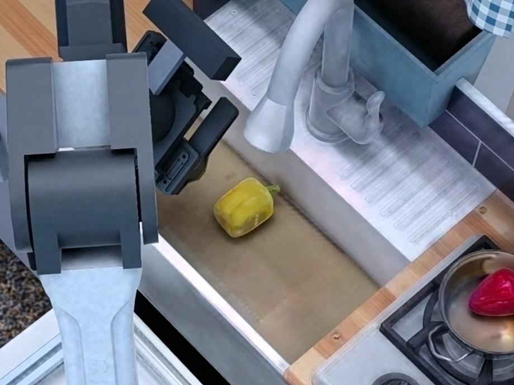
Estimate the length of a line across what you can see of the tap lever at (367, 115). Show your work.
Actual size ≈ 3.5 cm
Edges: (355, 103), (381, 129)
Size in the image = √((381 - 355)² + (129 - 103)²) = 37 px
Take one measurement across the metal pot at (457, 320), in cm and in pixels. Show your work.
Actual size ≈ 9.7 cm
Edges: (484, 358), (504, 250)
Size in the image = √((504 - 484)² + (358 - 250)²) = 110 px
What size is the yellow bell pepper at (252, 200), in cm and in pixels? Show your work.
Actual size ≈ 6.5 cm
Edges: (221, 225), (273, 185)
Size in the image = √((273 - 221)² + (225 - 185)²) = 66 px
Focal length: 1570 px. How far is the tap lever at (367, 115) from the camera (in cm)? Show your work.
Depth = focal length · actual size / size in the image = 1570 · 3.5 / 37 = 148.5 cm
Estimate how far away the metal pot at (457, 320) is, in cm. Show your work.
Depth = focal length · actual size / size in the image = 1570 · 9.7 / 110 = 138.4 cm
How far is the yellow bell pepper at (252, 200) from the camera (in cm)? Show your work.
Depth = focal length · actual size / size in the image = 1570 · 6.5 / 66 = 154.6 cm
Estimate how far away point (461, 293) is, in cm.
137.9
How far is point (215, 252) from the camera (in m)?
1.533
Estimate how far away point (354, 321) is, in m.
1.399
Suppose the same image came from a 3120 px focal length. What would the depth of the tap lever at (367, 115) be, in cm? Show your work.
Depth = focal length · actual size / size in the image = 3120 · 3.5 / 37 = 295.1 cm
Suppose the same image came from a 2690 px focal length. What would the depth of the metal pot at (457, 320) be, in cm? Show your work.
Depth = focal length · actual size / size in the image = 2690 · 9.7 / 110 = 237.2 cm
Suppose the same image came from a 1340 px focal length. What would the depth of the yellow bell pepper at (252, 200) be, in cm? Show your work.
Depth = focal length · actual size / size in the image = 1340 · 6.5 / 66 = 132.0 cm
